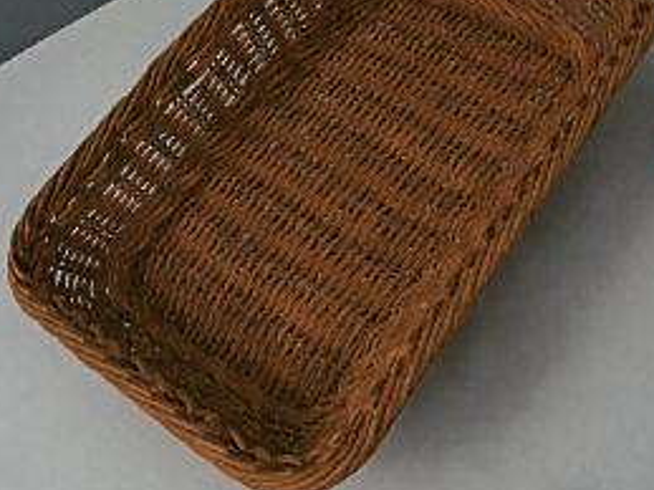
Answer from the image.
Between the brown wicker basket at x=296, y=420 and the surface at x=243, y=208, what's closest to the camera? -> the brown wicker basket at x=296, y=420
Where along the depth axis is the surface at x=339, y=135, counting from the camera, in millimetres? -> 411 mm
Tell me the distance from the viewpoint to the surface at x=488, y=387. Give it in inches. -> 13.8 in
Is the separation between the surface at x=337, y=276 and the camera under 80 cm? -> yes
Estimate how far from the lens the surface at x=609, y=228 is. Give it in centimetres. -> 37.4 cm
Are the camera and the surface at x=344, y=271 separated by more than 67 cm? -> no
